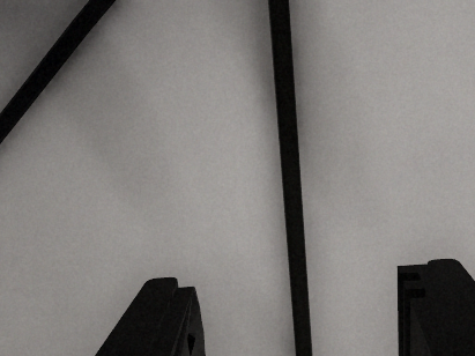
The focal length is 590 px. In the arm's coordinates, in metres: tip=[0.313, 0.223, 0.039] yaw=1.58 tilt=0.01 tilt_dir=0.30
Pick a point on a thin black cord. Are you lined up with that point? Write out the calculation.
Thin black cord: at (59, 51)
Going straight down, the gripper lands at: (303, 245)
Error right in the image ~ -0.034 m
Error up in the image ~ 0.033 m
Image right, in the arm's axes = (cos(yaw), sin(yaw)) = (cos(1.58), sin(1.58)) = (-0.009, 1.000)
Image up, in the arm's axes = (-sin(yaw), cos(yaw)) = (-1.000, -0.009)
Move = error right * image right + error up * image up = -0.034 * (-0.009, 1.000) + 0.033 * (-1.000, -0.009) = (-0.033, -0.034) m
Goal = tip + move = (0.313, 0.223) + (-0.033, -0.034) = (0.280, 0.189) m
Distance to move = sqrt((-0.033)**2 + (-0.034)**2) = 0.047 m
Lined up (within 0.02 m)? 0.047 >= 0.02, so no
